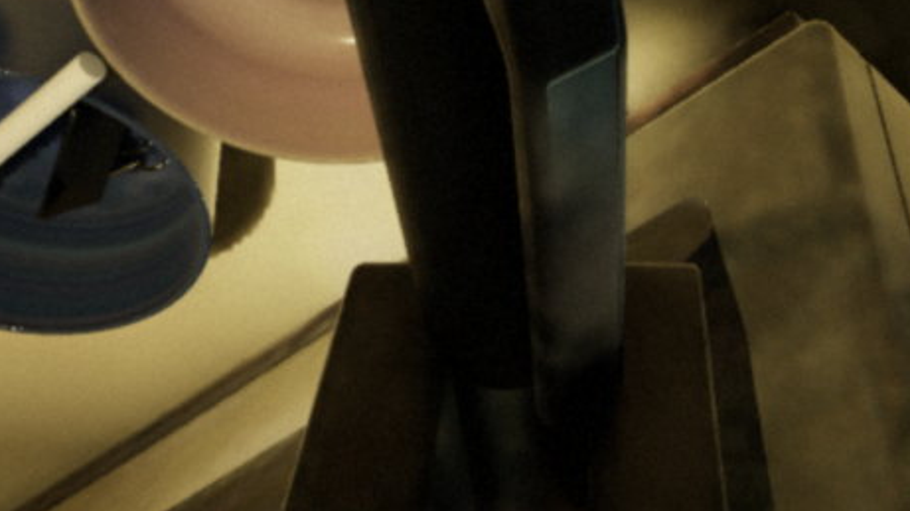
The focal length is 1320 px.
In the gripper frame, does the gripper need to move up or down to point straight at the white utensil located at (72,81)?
down

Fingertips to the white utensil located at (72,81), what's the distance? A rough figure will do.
roughly 26 cm

